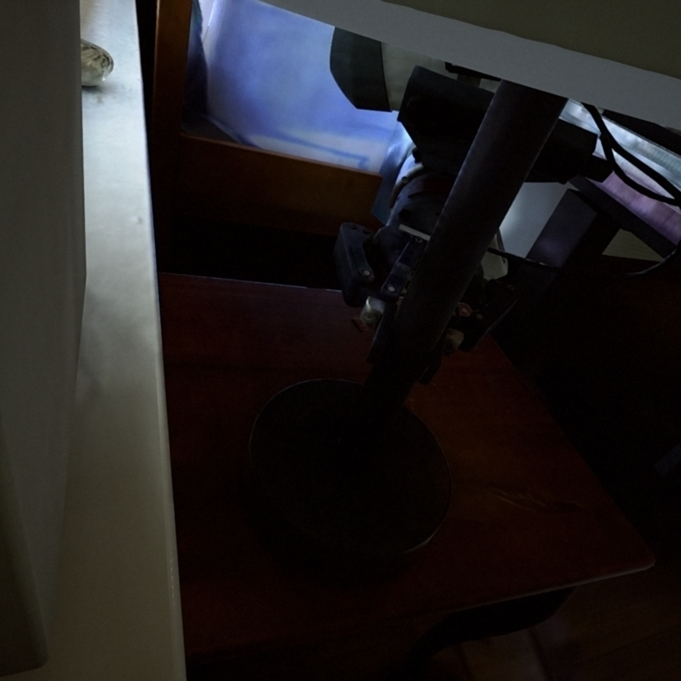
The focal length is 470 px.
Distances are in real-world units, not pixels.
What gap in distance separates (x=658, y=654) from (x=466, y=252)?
108.8 cm

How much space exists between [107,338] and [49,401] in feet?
0.280

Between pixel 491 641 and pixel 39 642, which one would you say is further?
pixel 491 641

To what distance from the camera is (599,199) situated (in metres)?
0.675

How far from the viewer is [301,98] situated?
0.758 meters

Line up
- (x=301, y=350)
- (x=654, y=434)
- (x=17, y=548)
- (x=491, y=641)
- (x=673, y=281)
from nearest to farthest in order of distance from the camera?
1. (x=17, y=548)
2. (x=301, y=350)
3. (x=491, y=641)
4. (x=654, y=434)
5. (x=673, y=281)

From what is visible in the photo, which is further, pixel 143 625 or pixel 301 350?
pixel 301 350

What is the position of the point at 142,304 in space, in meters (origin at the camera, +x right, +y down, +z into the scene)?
(-0.079, -0.015, 0.188)

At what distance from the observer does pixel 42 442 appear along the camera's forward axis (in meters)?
0.082

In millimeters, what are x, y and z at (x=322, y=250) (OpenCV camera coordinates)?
(-65, -331, 1720)

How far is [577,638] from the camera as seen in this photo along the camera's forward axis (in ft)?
2.876

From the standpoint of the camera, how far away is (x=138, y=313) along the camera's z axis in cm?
18.3

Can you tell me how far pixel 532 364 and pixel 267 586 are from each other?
1447mm

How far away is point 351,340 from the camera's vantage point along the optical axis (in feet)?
1.688

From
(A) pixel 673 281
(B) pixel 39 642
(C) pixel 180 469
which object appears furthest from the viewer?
(A) pixel 673 281

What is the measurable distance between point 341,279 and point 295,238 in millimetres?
1454

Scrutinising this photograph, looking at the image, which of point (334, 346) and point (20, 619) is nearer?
point (20, 619)

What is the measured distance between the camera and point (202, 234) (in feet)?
5.079

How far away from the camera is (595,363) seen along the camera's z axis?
4.048 feet

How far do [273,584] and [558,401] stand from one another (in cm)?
103.8

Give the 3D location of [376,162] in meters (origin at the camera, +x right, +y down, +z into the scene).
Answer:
(0.066, -0.330, 0.865)

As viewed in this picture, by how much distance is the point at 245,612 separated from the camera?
11.00 inches

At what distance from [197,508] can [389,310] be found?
186mm
